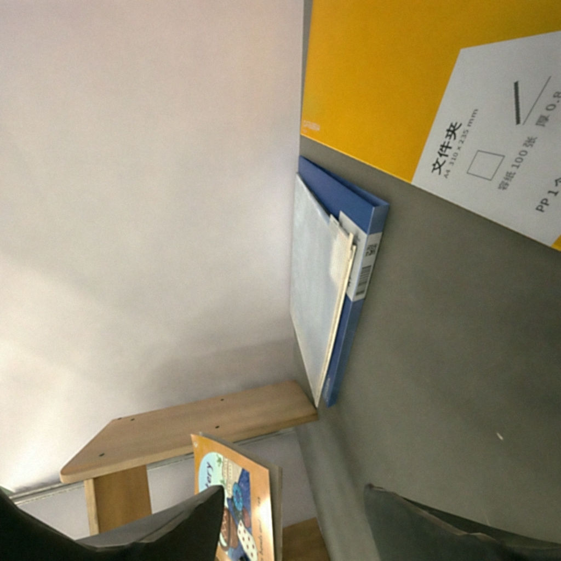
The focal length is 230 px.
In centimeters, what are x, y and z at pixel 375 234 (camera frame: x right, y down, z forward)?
(7.7, -3.8, 19.0)

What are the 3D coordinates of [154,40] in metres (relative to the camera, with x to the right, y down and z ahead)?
(-0.155, -0.296, 0.290)

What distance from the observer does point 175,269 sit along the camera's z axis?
461 mm

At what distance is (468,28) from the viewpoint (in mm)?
95

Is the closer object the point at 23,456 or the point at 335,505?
the point at 335,505

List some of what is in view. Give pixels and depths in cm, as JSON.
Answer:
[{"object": "translucent binder", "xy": [312, 263], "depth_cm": 33.9}, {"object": "wooden shelf", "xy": [116, 492], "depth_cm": 46.5}, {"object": "blue binder", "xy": [343, 207], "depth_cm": 22.5}]

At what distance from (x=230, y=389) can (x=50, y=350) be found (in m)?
0.440

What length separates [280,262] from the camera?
506 mm

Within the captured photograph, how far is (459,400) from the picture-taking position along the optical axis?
5.67 inches

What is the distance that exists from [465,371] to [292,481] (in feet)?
2.880

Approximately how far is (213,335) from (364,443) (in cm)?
40.0

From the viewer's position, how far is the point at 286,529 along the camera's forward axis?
25.20 inches

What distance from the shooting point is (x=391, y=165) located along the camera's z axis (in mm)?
145

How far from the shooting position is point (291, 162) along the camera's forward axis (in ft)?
1.320

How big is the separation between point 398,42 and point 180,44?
30.3 cm

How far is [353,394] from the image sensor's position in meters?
0.299

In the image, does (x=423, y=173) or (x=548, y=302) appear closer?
(x=548, y=302)

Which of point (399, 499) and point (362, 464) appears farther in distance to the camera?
point (362, 464)
